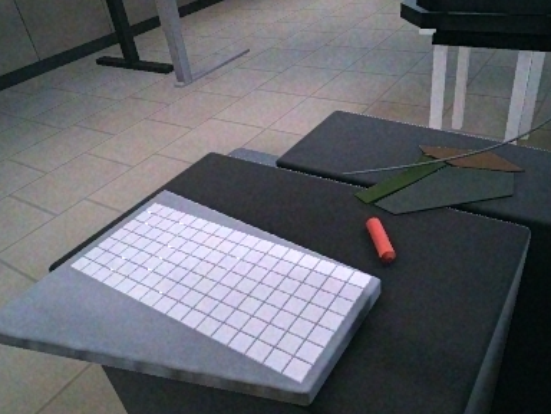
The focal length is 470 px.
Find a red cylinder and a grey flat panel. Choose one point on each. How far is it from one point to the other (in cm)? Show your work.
Red cylinder: at (388, 252), depth ≈ 49.4 cm
Grey flat panel: at (477, 189), depth ≈ 58.5 cm
Gap across the image ≈ 14.8 cm
Depth gap = 58.5 − 49.4 = 9.1 cm
Total distance = √(gap across the image² + depth gap²) = √(14.8² + 9.1²) = 17.4 cm
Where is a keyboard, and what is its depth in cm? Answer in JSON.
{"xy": [256, 315], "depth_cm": 43.6}
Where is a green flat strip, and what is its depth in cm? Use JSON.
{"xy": [385, 190], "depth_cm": 60.6}
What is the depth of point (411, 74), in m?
2.262
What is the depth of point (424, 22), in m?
0.249
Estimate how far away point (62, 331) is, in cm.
45.1
